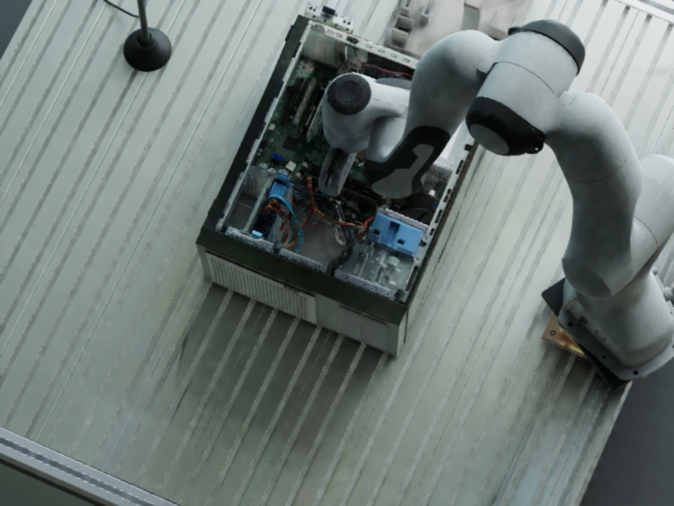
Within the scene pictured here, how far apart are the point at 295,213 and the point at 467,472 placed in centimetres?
52.3

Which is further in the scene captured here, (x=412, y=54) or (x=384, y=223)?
(x=412, y=54)

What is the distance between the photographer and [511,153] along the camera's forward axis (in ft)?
12.761

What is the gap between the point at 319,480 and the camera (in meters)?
4.351

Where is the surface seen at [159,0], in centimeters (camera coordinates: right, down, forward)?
(-30.7, -43.5, 462.9)

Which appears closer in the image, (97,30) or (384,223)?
(384,223)

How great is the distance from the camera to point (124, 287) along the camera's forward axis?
4456 millimetres

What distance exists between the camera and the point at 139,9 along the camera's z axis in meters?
4.426

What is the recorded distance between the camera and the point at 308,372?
441.1 cm

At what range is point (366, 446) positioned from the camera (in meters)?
4.383

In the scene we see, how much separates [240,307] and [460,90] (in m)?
0.687

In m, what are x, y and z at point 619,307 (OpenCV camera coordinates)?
(0.452, 0.087, 4.301)

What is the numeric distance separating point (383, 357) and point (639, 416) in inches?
37.36

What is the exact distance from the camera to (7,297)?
444.9cm

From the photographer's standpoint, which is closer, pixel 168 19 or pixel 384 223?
pixel 384 223

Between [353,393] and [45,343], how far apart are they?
517 mm

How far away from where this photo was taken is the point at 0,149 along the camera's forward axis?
4535 millimetres

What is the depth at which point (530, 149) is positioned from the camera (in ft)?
12.783

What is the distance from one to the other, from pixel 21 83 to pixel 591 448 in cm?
114.9

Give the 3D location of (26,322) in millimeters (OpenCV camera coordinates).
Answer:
(-513, 115, 4434)

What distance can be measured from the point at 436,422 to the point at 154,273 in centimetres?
53.0
